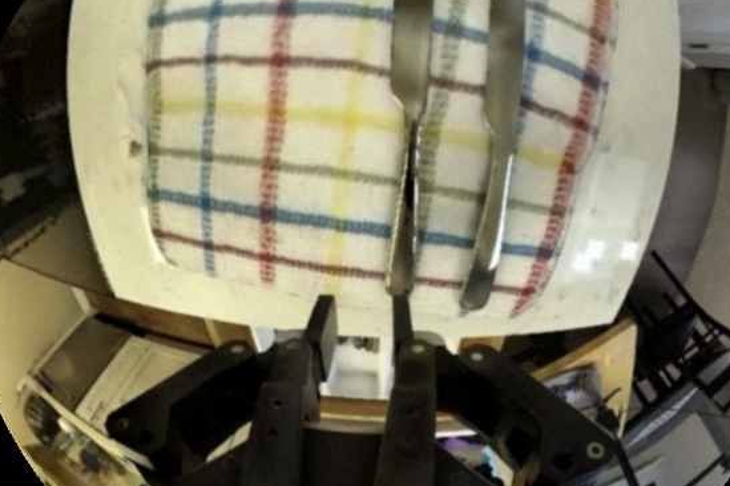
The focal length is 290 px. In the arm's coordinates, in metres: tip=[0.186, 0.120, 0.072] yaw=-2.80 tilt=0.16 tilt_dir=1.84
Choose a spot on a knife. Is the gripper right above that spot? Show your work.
Knife: pixel (509, 90)
Spot straight below the gripper: (369, 267)
Gap right in the image ≈ 0.073 m
Gap up in the image ≈ 0.105 m
Image right, in the arm's axes = (cos(yaw), sin(yaw)) = (cos(-2.80), sin(-2.80)) = (-0.942, -0.335)
Image up, in the arm's axes = (-sin(yaw), cos(yaw)) = (0.335, -0.942)
Move = gap right × image right + gap up × image up = 0.073 × (-0.942, -0.335) + 0.105 × (0.335, -0.942) = (-0.034, -0.123) m
Target = tip + move = (0.186, 0.120) + (-0.034, -0.123) = (0.152, -0.003) m
Distance to move = √((-0.034)² + (-0.123)²) = 0.128 m
Lined up (within 0.02 m)? 0.128 ≥ 0.02, so no
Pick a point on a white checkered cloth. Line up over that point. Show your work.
White checkered cloth: pixel (319, 144)
Spot straight below the gripper: (369, 267)
Gap right in the image ≈ -0.025 m
Gap up in the image ≈ 0.074 m
Image right, in the arm's axes = (cos(yaw), sin(yaw)) = (cos(-2.80), sin(-2.80)) = (-0.942, -0.335)
Image up, in the arm's axes = (-sin(yaw), cos(yaw)) = (0.335, -0.942)
Move = gap right × image right + gap up × image up = -0.025 × (-0.942, -0.335) + 0.074 × (0.335, -0.942) = (0.048, -0.061) m
Target = tip + move = (0.186, 0.120) + (0.048, -0.061) = (0.234, 0.059) m
Distance to move = √(0.048² + (-0.061)²) = 0.078 m
Lined up to begin with (within 0.02 m)? 0.078 ≥ 0.02, so no
